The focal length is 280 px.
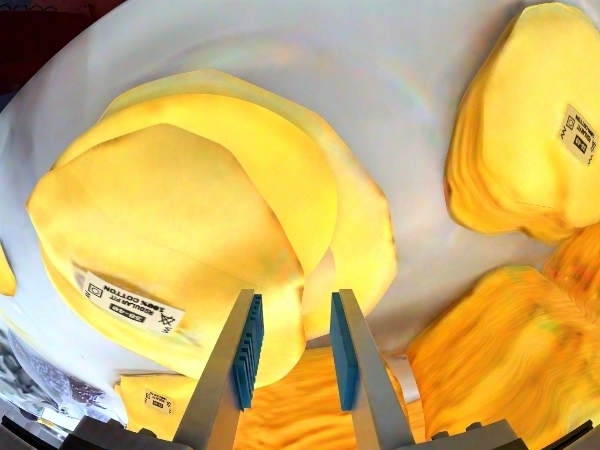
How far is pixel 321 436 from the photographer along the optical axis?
7.60 inches

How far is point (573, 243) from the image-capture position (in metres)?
0.21

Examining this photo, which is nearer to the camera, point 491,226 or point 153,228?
point 153,228

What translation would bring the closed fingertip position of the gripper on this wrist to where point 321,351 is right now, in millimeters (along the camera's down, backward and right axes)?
(99, -168, 25)

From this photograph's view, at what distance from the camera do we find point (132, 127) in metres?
0.11

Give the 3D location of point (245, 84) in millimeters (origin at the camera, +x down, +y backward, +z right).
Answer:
(-62, -113, -24)

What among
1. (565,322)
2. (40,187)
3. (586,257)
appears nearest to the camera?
(40,187)

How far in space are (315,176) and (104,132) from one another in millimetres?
103

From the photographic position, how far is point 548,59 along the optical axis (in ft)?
0.36

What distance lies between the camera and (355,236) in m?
0.14

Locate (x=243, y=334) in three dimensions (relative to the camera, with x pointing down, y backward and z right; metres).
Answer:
(0.036, -0.087, -0.018)

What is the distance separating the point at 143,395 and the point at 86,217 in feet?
1.27

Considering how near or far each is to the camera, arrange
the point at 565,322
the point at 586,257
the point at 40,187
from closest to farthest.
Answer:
1. the point at 40,187
2. the point at 565,322
3. the point at 586,257

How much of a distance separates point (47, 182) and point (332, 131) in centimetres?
14.4

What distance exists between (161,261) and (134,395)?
396mm

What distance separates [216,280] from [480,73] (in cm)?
20.5

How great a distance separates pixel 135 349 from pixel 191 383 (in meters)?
0.22

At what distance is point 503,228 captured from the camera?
20.0cm

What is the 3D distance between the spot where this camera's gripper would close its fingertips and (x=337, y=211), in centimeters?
5.1

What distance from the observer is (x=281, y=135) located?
11.6cm

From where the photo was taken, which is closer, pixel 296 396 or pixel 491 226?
pixel 491 226

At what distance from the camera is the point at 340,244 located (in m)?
0.14

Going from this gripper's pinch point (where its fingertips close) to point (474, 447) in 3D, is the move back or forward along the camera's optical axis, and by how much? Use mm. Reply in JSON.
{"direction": "back", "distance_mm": 86}

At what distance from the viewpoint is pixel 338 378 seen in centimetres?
8.8

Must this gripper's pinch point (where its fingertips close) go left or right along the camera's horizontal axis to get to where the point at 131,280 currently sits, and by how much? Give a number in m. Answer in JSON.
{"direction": "left", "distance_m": 0.078}

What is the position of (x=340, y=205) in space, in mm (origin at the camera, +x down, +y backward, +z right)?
(-9, -134, 19)

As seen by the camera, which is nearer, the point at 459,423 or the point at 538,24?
the point at 538,24
